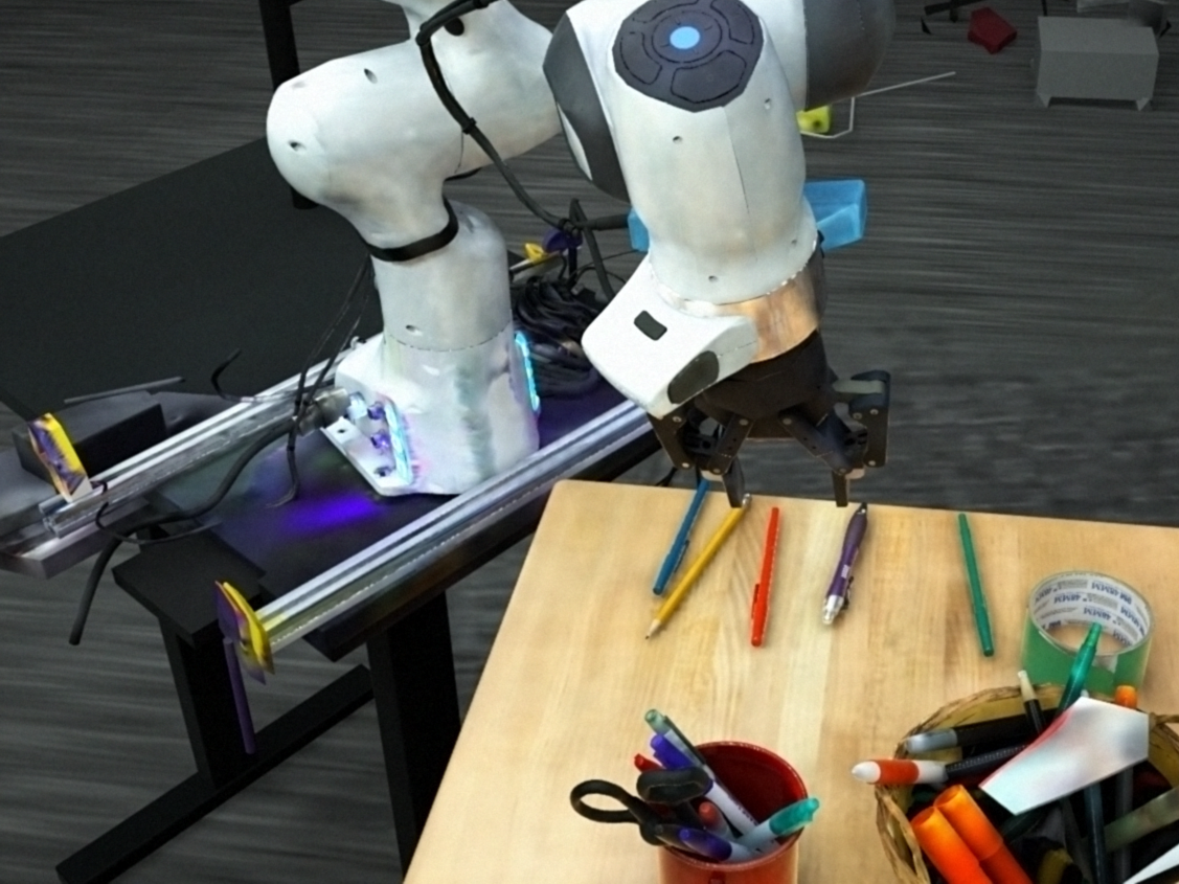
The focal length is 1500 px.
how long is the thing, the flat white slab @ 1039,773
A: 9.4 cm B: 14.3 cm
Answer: A
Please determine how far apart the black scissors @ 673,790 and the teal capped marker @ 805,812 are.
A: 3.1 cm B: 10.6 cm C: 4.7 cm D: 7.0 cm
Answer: D
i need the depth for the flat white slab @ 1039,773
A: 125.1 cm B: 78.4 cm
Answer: B
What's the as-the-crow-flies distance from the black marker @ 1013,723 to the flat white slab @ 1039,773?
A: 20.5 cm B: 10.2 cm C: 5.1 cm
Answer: C
